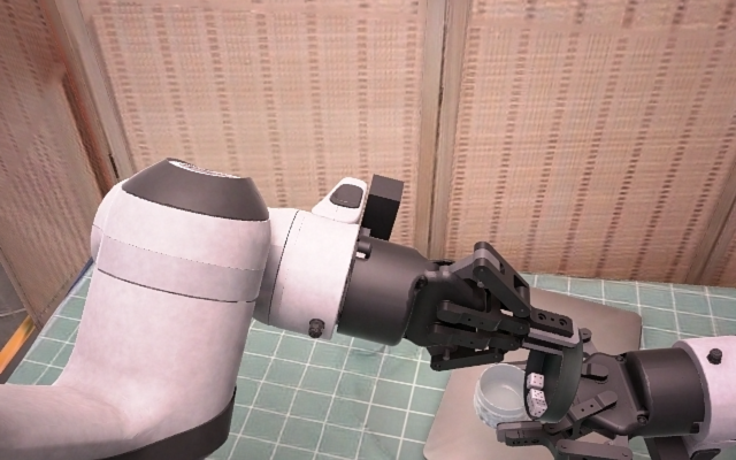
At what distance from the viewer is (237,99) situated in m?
0.89

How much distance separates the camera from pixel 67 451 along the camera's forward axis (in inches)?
11.18

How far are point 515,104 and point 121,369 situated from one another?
0.70 metres

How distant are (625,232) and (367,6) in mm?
567

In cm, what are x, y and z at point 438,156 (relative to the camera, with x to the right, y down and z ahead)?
(10.6, -10.9, 95.8)

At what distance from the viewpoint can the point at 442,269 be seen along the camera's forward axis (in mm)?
453

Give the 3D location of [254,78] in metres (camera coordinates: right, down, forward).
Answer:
(-0.154, -0.205, 0.871)

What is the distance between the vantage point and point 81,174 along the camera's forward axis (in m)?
1.03

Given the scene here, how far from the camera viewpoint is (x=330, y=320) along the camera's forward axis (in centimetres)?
44.0

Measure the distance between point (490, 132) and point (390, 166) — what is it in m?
0.16

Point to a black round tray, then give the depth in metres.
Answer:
(569, 366), 0.467 metres

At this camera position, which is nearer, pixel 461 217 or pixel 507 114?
pixel 507 114

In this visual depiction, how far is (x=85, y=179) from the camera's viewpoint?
3.386 feet

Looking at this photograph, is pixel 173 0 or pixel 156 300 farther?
pixel 173 0

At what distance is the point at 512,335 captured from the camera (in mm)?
476

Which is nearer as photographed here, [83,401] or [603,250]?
[83,401]

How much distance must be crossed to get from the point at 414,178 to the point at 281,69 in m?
0.27

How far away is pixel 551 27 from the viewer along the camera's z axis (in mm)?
822
